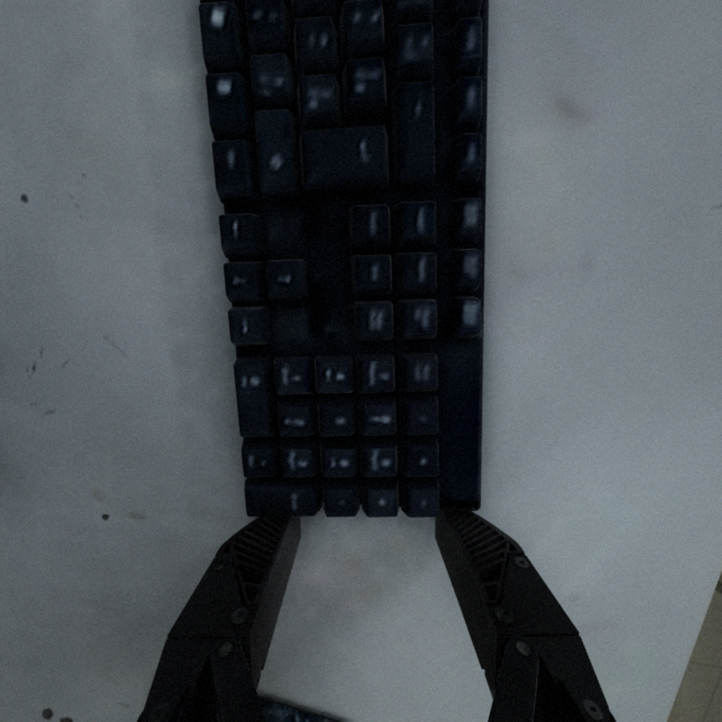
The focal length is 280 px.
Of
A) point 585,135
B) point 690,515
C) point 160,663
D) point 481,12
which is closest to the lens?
point 160,663

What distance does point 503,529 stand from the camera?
165mm

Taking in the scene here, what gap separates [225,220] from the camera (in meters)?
0.123

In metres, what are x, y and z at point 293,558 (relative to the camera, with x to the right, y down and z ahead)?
(-0.034, 0.099, 0.142)

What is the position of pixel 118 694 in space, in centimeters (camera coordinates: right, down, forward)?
(-15.2, 20.8, 17.8)

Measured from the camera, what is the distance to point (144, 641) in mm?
173

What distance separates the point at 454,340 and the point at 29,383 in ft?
0.738

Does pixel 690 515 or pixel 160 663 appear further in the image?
pixel 690 515

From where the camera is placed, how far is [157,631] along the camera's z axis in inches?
6.79

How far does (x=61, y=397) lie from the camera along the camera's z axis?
0.509ft

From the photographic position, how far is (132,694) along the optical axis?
178 millimetres

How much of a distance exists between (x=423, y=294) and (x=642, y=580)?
0.216 meters

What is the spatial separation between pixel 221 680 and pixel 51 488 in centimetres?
16.5

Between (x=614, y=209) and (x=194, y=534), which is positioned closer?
(x=614, y=209)

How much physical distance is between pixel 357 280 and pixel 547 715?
0.149 m

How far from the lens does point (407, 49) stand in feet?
0.363

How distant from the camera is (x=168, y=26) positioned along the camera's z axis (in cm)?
13.4
